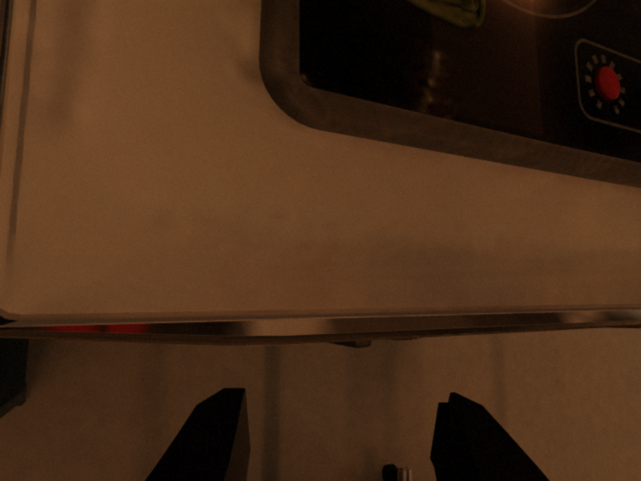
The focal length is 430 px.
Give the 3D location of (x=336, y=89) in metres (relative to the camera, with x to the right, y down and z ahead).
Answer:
(0.004, -0.036, 0.104)

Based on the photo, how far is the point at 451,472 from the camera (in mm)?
102

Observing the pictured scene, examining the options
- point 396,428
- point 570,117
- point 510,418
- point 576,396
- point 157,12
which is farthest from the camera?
point 576,396

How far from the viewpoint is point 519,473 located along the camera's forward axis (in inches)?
3.54

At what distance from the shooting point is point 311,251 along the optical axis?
0.101 meters

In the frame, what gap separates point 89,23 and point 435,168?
88 millimetres

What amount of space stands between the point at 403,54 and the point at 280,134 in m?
0.042

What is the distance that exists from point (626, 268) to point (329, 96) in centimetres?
12.4

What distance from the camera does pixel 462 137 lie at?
0.119m

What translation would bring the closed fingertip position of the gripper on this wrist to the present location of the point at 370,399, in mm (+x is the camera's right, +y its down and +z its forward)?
(96, 271, 742)

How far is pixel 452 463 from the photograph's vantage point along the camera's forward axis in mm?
100

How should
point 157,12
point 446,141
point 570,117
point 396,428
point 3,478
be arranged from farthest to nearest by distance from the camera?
point 396,428
point 3,478
point 570,117
point 446,141
point 157,12

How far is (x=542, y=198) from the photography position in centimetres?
13.7

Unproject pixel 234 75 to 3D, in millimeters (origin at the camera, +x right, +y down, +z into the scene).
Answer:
(-19, -38, 98)

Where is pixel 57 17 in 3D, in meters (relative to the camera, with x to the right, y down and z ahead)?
(-0.051, -0.043, 0.084)

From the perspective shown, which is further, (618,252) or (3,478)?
(3,478)

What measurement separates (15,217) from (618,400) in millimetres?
1485

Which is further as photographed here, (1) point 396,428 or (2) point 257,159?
(1) point 396,428

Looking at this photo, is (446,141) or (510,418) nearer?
(446,141)

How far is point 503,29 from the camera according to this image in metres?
0.132

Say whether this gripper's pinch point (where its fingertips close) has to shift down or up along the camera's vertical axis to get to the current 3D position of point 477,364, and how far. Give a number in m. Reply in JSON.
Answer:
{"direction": "down", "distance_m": 0.237}

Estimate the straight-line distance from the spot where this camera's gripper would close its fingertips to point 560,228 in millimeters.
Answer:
91

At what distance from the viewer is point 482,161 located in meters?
0.128

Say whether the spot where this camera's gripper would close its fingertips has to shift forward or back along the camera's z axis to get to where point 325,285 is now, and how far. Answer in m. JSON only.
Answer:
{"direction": "back", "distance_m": 0.021}

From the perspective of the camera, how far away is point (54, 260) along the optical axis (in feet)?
0.259

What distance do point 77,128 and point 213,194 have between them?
28 millimetres
